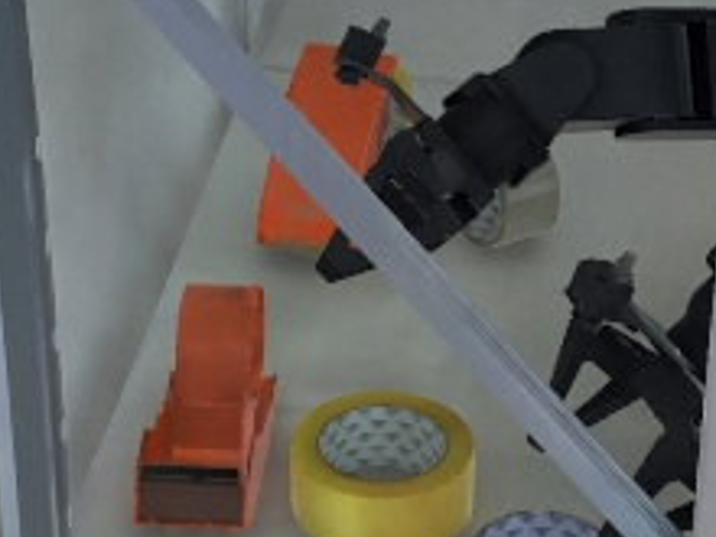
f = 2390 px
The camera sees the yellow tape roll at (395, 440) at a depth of 149 centimeters.
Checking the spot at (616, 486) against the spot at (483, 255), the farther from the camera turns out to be the spot at (483, 255).
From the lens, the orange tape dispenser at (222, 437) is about 152 centimeters away.
